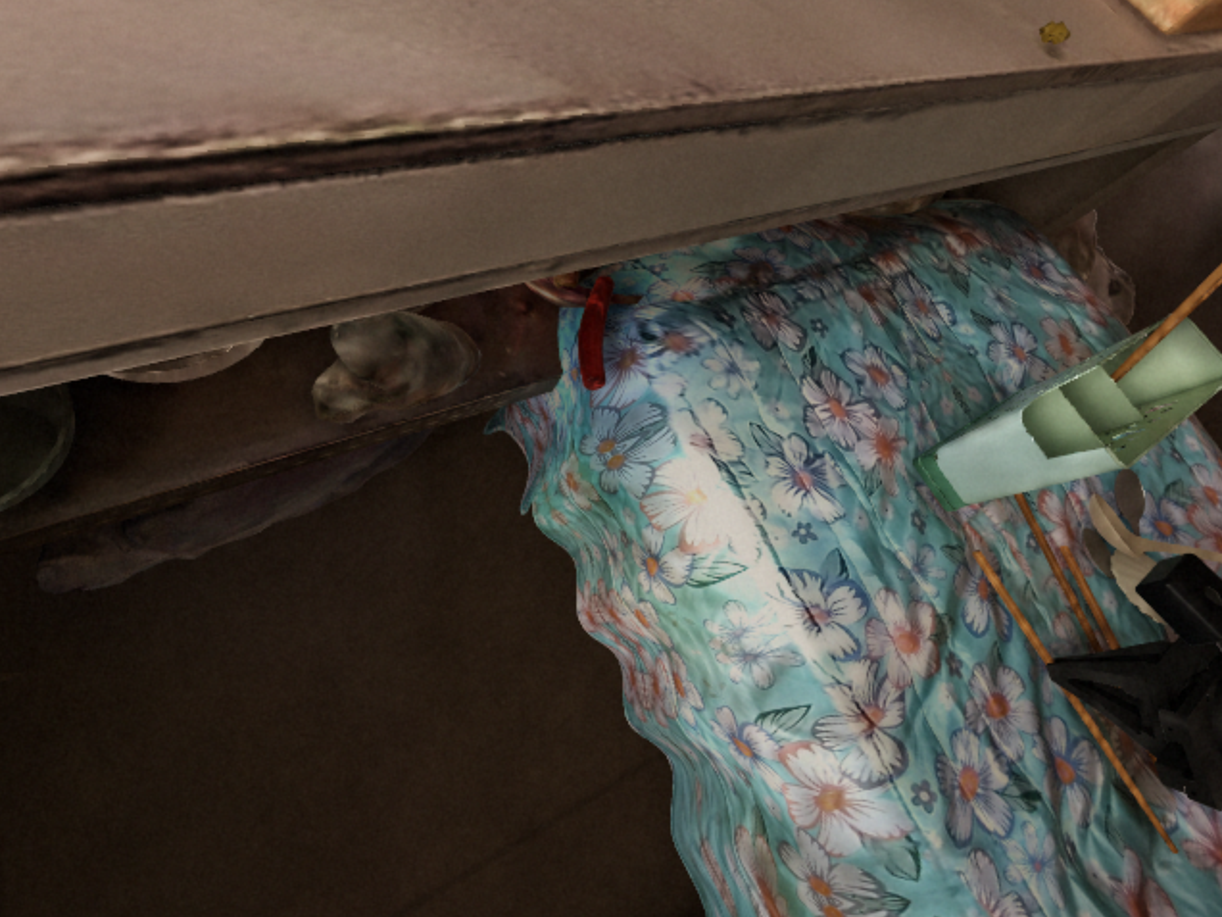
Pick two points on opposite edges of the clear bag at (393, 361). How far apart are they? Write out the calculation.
Real span ~ 14.5 cm
Edge pixels: (319, 378), (474, 343)
Span in pixels = sqrt((474 - 319)**2 + (378 - 343)**2) = 159 px
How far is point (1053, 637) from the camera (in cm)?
49.5
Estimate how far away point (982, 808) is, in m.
0.420
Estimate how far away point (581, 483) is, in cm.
58.1
